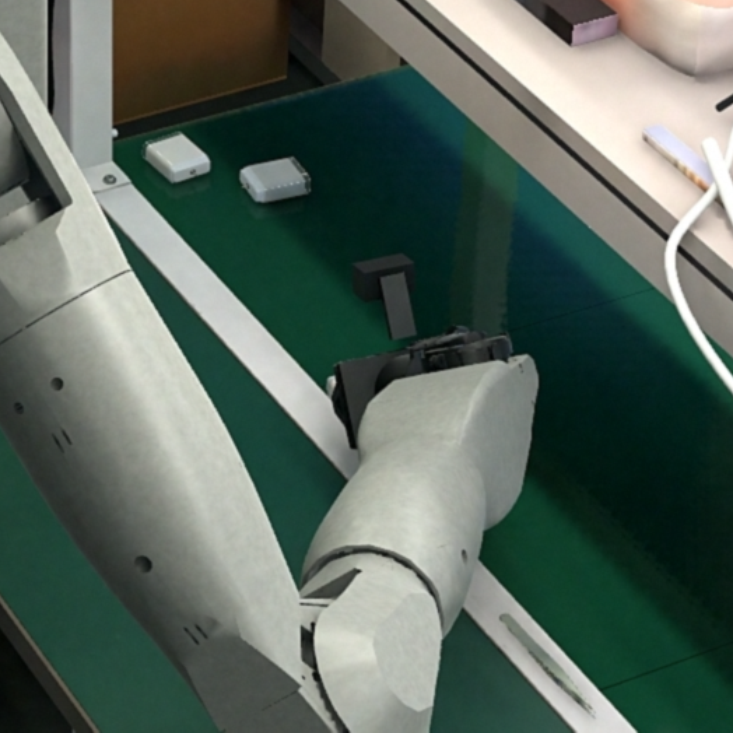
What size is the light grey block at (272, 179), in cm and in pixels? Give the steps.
Actual size ≈ 5.9 cm
Endpoints: (242, 186), (307, 173)
Size in the image = √((307 - 242)² + (186 - 173)²) = 66 px
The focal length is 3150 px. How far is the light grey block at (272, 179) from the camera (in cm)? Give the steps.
Distance from the camera = focal length · actual size / size in the image = 3150 · 5.9 / 66 = 281.6 cm
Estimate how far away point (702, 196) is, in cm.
205.3
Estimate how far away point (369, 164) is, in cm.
286.5
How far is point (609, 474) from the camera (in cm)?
251.5
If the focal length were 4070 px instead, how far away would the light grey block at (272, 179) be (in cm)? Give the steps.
Distance from the camera = focal length · actual size / size in the image = 4070 · 5.9 / 66 = 363.8 cm
